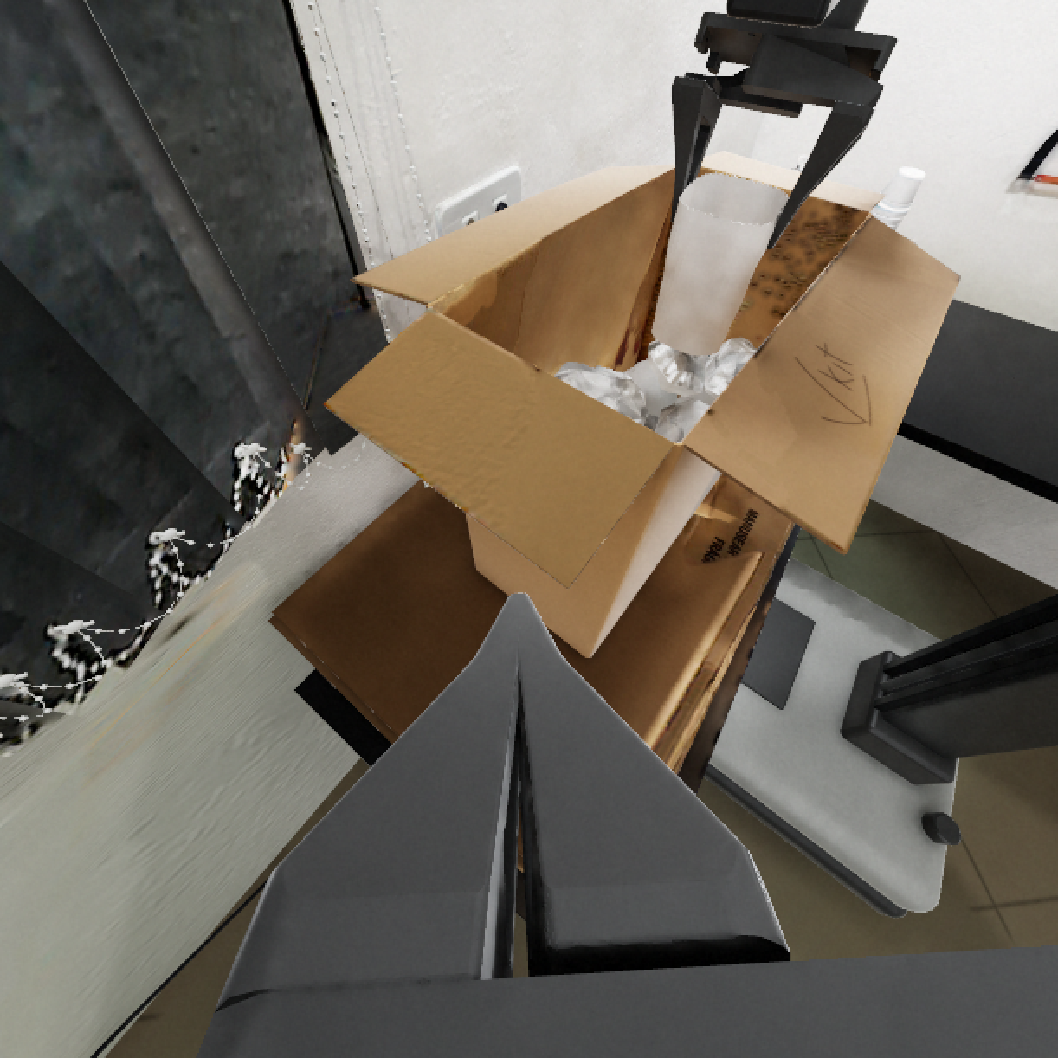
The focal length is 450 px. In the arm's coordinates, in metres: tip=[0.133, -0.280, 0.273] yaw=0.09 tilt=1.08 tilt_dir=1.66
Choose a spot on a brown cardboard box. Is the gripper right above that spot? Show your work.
Brown cardboard box: at (525, 463)
Spot straight below the gripper: (521, 754)
Error right in the picture: about 0.003 m
Error up in the picture: about 0.078 m
Picture right, in the arm's axes = (cos(yaw), sin(yaw)) = (cos(0.09), sin(0.09)) = (0.996, 0.090)
Picture up, in the arm's axes = (-sin(yaw), cos(yaw)) = (-0.090, 0.996)
Move = error right * picture right + error up * picture up = 0.003 * (0.996, 0.090) + 0.078 * (-0.090, 0.996) = (-0.004, 0.078) m
New position = tip + move = (0.133, -0.280) + (-0.004, 0.078) = (0.129, -0.202) m
Length of the move = sqrt((-0.004)^2 + 0.078^2) = 0.078 m
Lined up (within 0.02 m)? 0.078 >= 0.02, so no
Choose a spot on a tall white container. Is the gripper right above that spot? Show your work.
Tall white container: at (688, 317)
Spot straight below the gripper: (521, 754)
Error right in the picture: about 0.130 m
Error up in the picture: about 0.258 m
Picture right, in the arm's axes = (cos(yaw), sin(yaw)) = (cos(0.09), sin(0.09)) = (0.996, 0.090)
Picture up, in the arm's axes = (-sin(yaw), cos(yaw)) = (-0.090, 0.996)
Move = error right * picture right + error up * picture up = 0.130 * (0.996, 0.090) + 0.258 * (-0.090, 0.996) = (0.106, 0.269) m
New position = tip + move = (0.133, -0.280) + (0.106, 0.269) = (0.239, -0.011) m
Length of the move = sqrt(0.106^2 + 0.269^2) = 0.289 m
Lined up (within 0.02 m)? 0.289 >= 0.02, so no
